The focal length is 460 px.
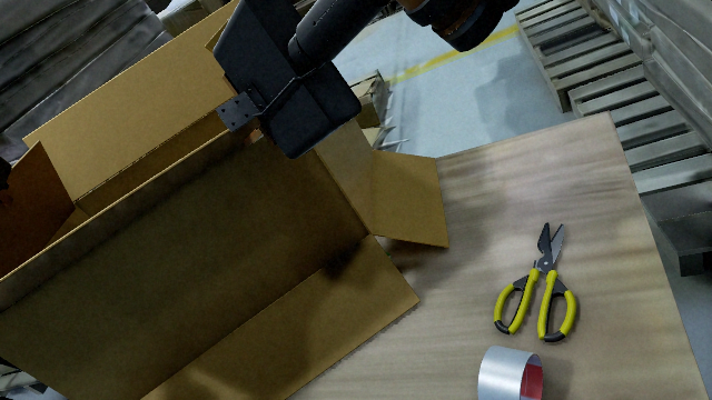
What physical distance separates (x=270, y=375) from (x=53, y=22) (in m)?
1.488

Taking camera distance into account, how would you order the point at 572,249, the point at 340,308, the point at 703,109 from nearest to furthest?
1. the point at 572,249
2. the point at 340,308
3. the point at 703,109

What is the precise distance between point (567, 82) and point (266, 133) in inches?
77.59

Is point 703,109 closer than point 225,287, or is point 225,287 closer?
point 225,287

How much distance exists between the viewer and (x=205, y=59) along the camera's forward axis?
0.842 meters

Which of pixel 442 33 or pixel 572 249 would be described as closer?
pixel 442 33

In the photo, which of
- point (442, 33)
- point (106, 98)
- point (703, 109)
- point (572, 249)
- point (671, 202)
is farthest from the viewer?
point (671, 202)

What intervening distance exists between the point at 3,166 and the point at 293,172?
0.372 metres

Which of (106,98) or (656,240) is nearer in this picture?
(106,98)

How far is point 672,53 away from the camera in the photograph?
4.530 ft

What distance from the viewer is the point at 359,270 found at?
76.7cm

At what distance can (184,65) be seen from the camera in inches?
32.98

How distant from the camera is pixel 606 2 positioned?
1.866m

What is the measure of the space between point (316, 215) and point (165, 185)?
24.7 centimetres

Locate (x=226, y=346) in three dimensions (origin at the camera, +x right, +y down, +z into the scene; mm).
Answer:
(-216, 244, 760)

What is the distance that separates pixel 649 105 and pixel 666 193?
1.600ft

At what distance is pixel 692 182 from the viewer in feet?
4.660

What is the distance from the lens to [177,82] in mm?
841

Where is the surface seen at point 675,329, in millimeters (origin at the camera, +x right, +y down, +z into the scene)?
(379, 154, 540)

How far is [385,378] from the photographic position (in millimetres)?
678

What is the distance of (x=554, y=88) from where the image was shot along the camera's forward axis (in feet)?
6.941

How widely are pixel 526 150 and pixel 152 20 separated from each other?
1.813 meters

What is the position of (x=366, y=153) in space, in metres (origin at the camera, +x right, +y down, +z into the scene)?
(0.022, -0.096, 0.945)
